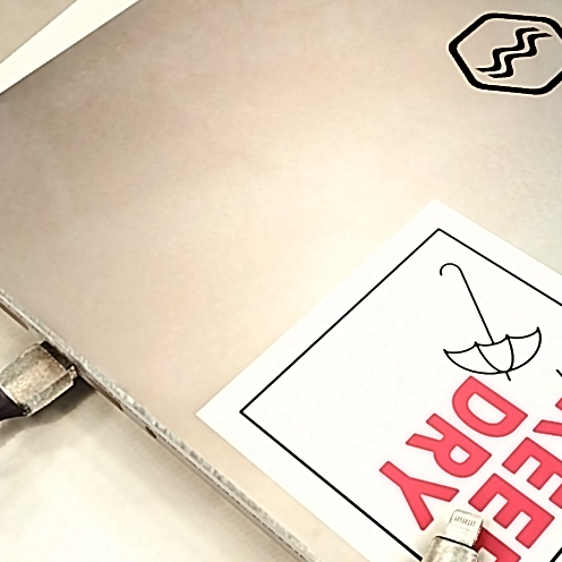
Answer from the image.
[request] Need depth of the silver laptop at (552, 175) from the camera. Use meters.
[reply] Approximately 0.260m.
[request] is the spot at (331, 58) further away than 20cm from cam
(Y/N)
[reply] Y
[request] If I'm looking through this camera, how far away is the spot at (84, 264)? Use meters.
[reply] Around 0.252m.
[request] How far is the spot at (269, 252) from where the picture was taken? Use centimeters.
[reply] The camera is 25.0cm from the spot at (269, 252).
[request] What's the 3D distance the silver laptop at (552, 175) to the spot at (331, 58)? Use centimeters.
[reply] approx 8.0cm
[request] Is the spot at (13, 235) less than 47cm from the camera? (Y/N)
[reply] Y
